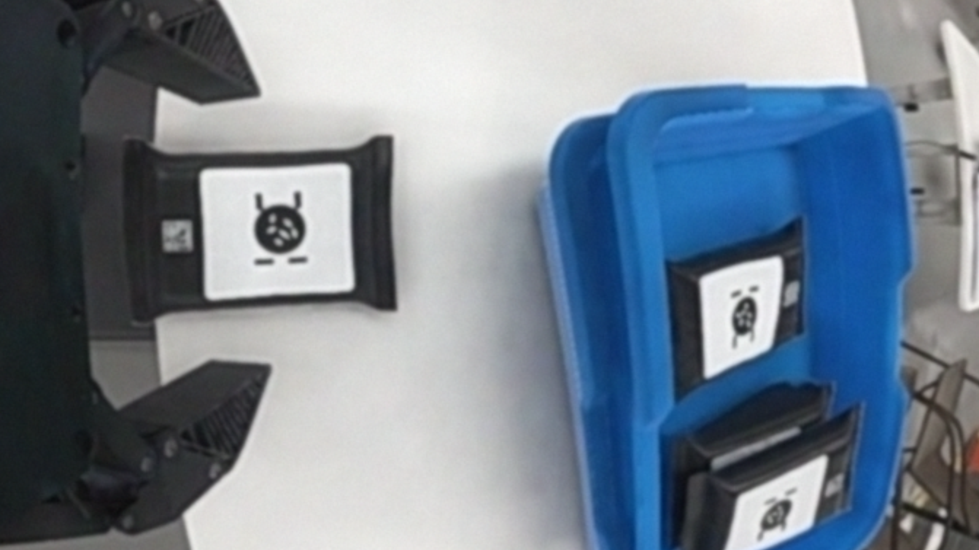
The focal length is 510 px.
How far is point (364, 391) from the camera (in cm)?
25.3
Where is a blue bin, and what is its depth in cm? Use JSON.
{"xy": [562, 206], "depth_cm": 19.7}
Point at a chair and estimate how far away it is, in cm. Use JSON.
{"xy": [963, 486], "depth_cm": 84.8}
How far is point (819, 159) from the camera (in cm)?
27.1
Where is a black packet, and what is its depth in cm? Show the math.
Pixel: (251, 238)
Edge pixels: (256, 150), (260, 309)
Apparent size = sqrt((260 - 256)**2 + (309 - 150)**2) = 159 px
True size ~ 6.9 cm
Distance from the camera = focal length * true size / apparent size = 510 * 6.9 / 159 = 22.1 cm
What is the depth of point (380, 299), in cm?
24.1
